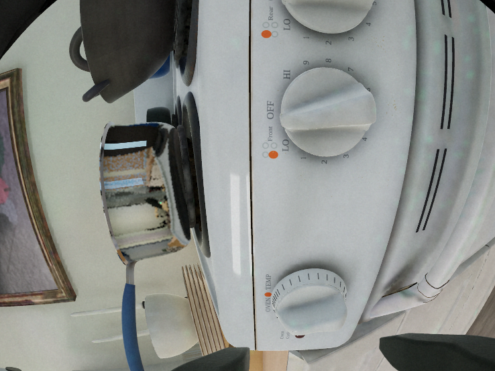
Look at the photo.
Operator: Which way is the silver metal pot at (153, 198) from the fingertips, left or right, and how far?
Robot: The lateral shift required before the jaws line up with the silver metal pot is 5.1 inches left.
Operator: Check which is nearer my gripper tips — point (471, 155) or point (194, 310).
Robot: From the fingertips, the nearer of point (471, 155) and point (194, 310) is point (471, 155).
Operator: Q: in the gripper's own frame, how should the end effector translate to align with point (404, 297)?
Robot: In the plane normal to the approach direction, the tool must move to align with point (404, 297) by 3.7 inches right and 0.6 inches up.
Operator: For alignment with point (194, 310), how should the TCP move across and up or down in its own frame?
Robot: To line the gripper up with point (194, 310) in its own frame, it should move 6.6 inches left and 1.7 inches down.
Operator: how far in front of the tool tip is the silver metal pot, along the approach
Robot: The fingertips would draw level with the silver metal pot after a forward move of 2.7 inches.
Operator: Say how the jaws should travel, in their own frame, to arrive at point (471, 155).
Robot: Using the gripper's own axes, the move from the fingertips to point (471, 155) is 6.2 inches right, 5.2 inches up and 1.0 inches forward.
